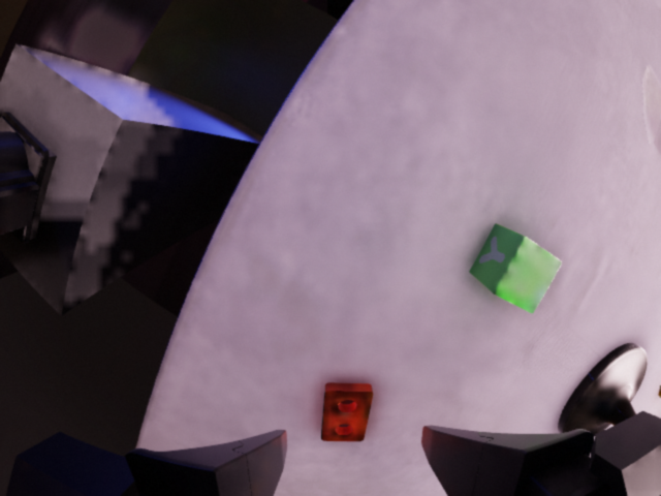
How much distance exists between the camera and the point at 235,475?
0.067 meters

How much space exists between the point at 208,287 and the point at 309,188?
6.9cm

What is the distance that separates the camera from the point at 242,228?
13.6 cm

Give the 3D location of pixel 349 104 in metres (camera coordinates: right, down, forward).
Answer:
(0.008, -0.060, 0.121)

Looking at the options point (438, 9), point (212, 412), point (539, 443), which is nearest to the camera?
point (539, 443)

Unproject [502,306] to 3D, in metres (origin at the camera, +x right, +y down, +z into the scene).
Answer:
(0.091, 0.031, 0.146)

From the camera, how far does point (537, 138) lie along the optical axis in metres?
0.122

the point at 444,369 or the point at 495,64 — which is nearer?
the point at 495,64

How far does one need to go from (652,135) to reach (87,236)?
1.189 feet

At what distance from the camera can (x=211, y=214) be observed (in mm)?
419

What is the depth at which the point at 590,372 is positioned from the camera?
0.526 feet

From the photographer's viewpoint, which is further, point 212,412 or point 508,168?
point 212,412

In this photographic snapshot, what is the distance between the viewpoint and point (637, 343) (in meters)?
0.158

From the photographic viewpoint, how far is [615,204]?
129 millimetres

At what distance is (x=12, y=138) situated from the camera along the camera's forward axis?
4.09 inches

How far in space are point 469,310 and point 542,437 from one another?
0.085 metres

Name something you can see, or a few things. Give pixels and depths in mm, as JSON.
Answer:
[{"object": "green cube", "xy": [517, 265], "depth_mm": 111}, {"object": "red block", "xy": [333, 407], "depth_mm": 155}]

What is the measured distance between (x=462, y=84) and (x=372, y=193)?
6.5 centimetres
